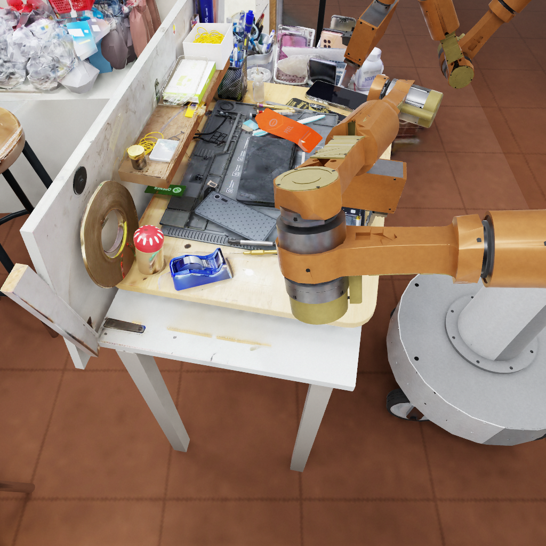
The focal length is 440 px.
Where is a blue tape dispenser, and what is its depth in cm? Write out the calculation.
Position in the image: (218, 269)
Opposite edges: (171, 275), (226, 262)
Size in pixels = sqrt((226 - 171)^2 + (275 - 262)^2) = 57 px
Real size: about 9.7 cm
Distance from the camera = focal length * real size / size in pixels = 440 * 9.7 / 57 = 74.9 cm
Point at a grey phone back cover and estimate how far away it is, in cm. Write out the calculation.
Position in the image: (253, 229)
Opposite edges: (202, 201), (270, 232)
Size in pixels = sqrt((270 - 202)^2 + (232 - 201)^2) = 75 px
Real size: about 15.7 cm
Distance from the camera = focal length * real size / size in pixels = 440 * 15.7 / 75 = 92.1 cm
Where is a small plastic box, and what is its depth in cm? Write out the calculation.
Position in the image: (163, 151)
Opposite edges: (153, 148), (175, 152)
Size in pixels = sqrt((175 - 153)^2 + (152 - 148)^2) = 22 px
Real size: about 4.2 cm
Distance from the camera = focal length * real size / size in pixels = 440 * 4.2 / 22 = 84.0 cm
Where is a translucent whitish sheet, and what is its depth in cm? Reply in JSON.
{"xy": [298, 54], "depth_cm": 115.4}
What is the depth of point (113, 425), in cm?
142.4
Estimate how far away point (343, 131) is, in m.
0.47
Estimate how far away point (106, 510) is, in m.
1.28
